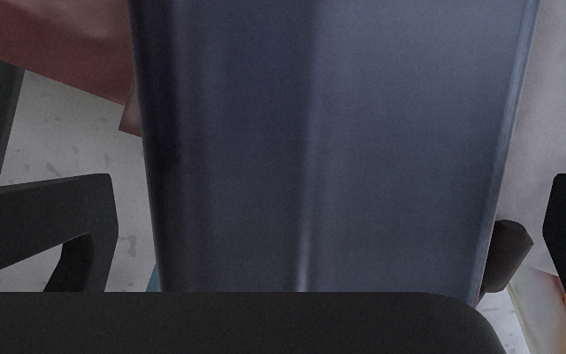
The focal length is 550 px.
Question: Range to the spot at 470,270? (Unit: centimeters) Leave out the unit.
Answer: 12.1

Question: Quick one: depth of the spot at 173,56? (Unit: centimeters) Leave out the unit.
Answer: 10.6

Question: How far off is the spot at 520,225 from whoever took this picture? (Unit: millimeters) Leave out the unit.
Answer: 137

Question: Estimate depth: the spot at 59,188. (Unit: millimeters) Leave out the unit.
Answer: 86

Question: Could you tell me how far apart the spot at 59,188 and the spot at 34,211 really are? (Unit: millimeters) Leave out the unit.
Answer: 8

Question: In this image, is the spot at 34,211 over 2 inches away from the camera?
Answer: Yes

